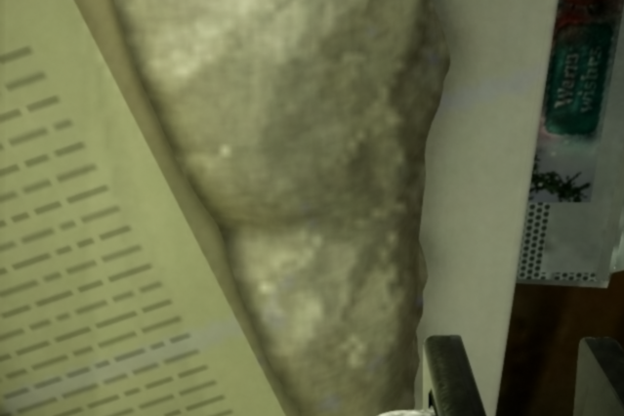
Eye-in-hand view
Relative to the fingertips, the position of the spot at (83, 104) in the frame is higher.
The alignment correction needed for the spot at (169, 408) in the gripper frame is 77 millimeters left and 24 millimeters down.
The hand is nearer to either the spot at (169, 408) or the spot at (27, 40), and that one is the spot at (169, 408).
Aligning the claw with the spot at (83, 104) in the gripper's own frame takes 84 millimeters left and 53 millimeters up.
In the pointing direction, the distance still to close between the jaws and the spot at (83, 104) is 13 millimeters.
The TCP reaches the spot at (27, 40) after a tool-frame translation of 91 millimeters left, 65 millimeters up and 8 millimeters forward.
